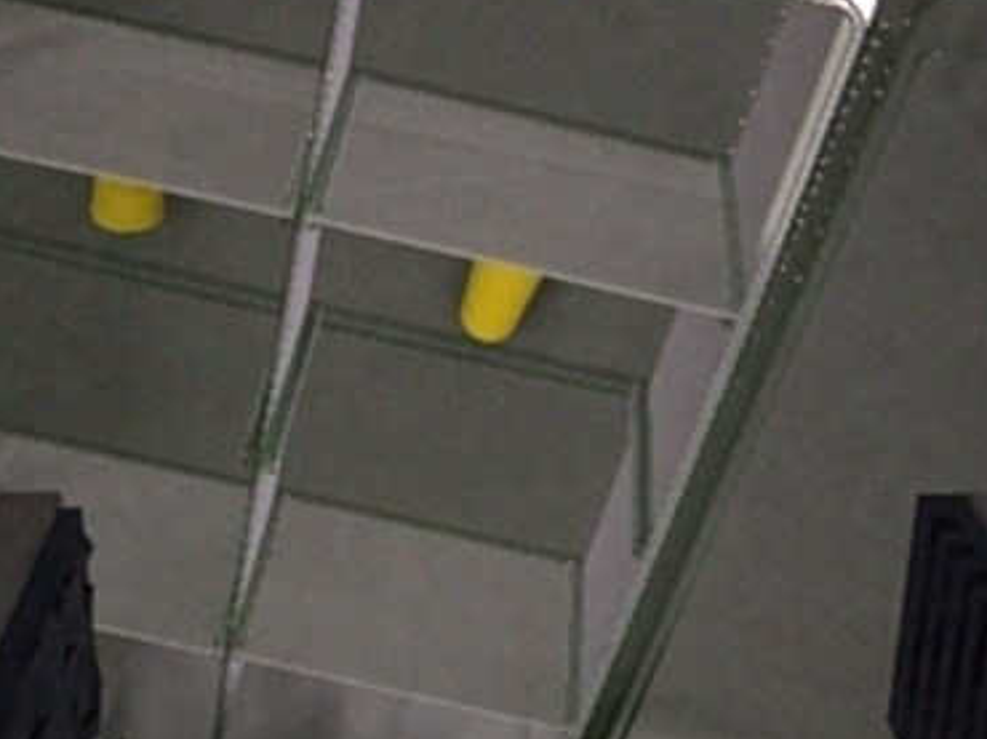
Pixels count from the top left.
1. Give me the longest visible dimension of the divider near (356, 614). (in cm) Round it. Write numbers in words.
Six centimetres.
